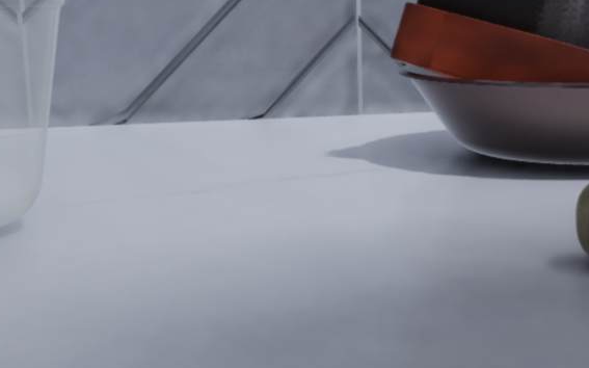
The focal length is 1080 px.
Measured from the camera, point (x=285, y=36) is 499 mm away.
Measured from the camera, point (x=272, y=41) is 499 mm away.
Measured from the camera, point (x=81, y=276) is 221 mm away.
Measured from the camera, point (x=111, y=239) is 254 mm away.
